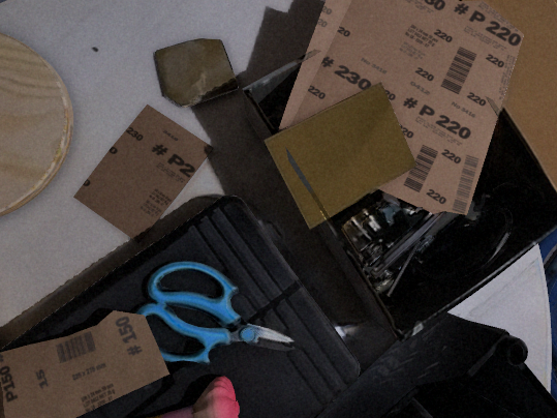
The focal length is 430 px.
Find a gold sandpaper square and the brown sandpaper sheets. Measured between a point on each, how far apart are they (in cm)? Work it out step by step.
Gold sandpaper square: at (371, 145), depth ≈ 41.8 cm
Brown sandpaper sheets: at (371, 45), depth ≈ 42.5 cm
Difference across the image ≈ 10.0 cm
Depth difference = 42.5 - 41.8 = 0.7 cm
Total distance = √(difference across the image² + depth difference²) = √(10.0² + 0.7²) = 10.0 cm
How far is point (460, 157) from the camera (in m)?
0.43
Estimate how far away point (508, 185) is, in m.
0.47
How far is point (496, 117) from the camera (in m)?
0.44
